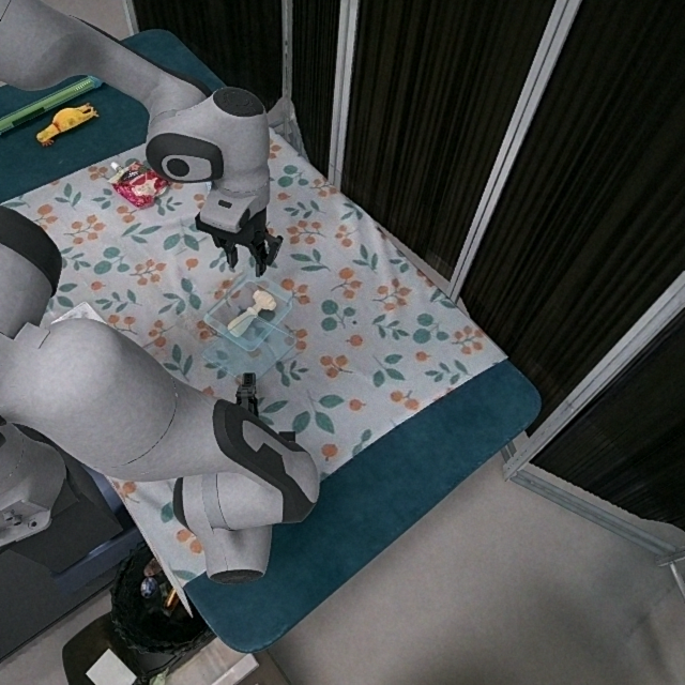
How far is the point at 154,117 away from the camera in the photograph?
0.879m

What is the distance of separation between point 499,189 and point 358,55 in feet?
1.680

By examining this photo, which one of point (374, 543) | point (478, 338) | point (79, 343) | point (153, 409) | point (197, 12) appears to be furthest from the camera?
point (197, 12)

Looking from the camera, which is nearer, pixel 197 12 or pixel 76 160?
pixel 76 160

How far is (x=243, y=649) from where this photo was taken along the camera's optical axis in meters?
0.916

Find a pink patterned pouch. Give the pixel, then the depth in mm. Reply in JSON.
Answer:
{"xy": [138, 174], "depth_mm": 1337}

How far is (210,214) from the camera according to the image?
928mm

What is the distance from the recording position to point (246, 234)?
94.1cm

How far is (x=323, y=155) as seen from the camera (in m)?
1.985

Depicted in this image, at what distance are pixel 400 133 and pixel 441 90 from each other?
8.20 inches

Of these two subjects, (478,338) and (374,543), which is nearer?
(374,543)

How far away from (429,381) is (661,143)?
54.9cm

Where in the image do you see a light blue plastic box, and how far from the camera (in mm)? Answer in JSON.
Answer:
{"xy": [247, 277], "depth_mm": 1235}

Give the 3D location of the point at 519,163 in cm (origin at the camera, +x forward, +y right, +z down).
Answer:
(134.7, 39.3, -39.8)

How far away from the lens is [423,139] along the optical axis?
156.0 cm

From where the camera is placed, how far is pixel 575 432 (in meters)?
1.406

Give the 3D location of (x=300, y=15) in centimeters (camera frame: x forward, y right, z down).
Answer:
(186.5, -13.0, -100.4)

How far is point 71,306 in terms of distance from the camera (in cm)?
118.5

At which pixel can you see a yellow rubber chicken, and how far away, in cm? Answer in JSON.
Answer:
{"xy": [71, 116], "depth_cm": 139.7}

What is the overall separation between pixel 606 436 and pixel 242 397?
2.837 feet
